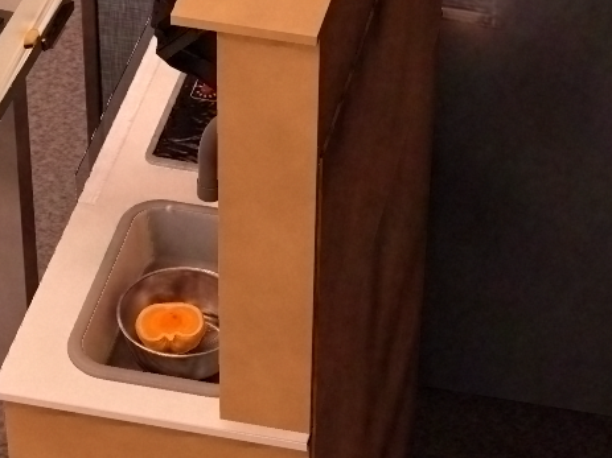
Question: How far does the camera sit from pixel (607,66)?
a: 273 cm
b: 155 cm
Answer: a: 273 cm

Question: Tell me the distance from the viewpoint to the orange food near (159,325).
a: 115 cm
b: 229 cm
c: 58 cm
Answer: b: 229 cm

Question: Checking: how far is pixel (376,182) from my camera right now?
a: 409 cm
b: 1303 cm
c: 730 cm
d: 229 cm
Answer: d: 229 cm

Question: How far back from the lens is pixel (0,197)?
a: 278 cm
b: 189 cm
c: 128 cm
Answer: a: 278 cm

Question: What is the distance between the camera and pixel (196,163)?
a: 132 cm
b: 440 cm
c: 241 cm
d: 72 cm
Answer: c: 241 cm

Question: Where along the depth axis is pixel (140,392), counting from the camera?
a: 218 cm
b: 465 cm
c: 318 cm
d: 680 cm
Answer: a: 218 cm

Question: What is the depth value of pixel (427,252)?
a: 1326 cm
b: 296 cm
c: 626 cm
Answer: b: 296 cm

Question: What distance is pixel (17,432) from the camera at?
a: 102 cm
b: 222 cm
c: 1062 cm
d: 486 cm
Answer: b: 222 cm

